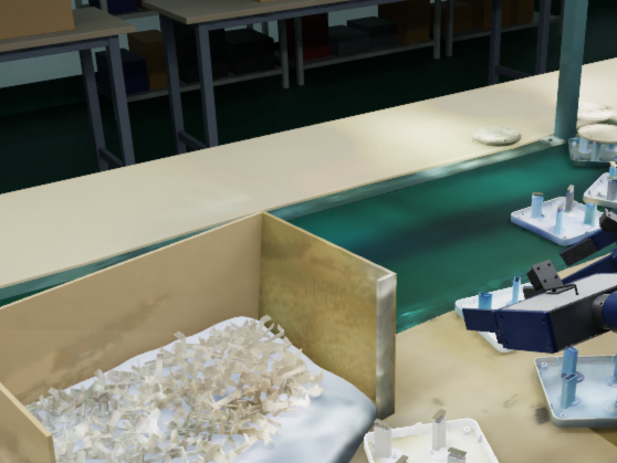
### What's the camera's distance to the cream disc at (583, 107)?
225 centimetres

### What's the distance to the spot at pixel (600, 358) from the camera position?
123 centimetres

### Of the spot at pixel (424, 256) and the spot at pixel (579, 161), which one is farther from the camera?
the spot at pixel (579, 161)

